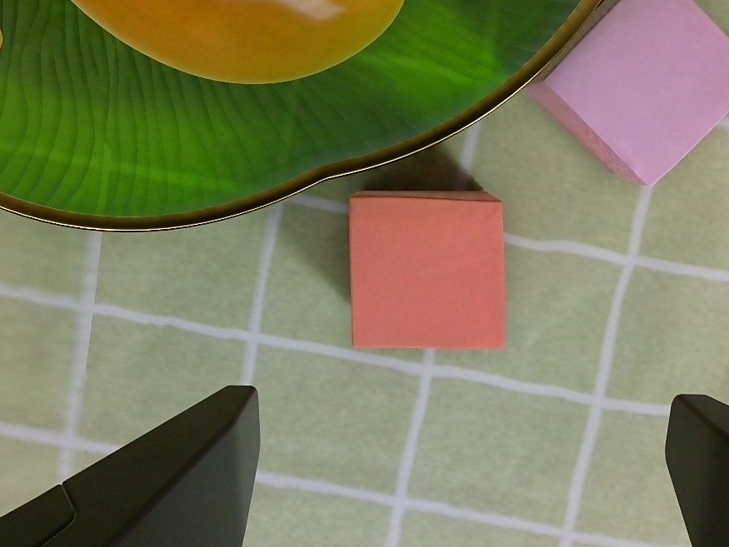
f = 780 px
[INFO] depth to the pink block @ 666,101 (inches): 6
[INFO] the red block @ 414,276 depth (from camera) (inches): 7
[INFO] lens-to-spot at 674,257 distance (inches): 8
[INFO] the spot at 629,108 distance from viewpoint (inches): 7
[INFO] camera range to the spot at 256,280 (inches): 8
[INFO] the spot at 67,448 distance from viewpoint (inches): 9
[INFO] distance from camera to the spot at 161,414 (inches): 9
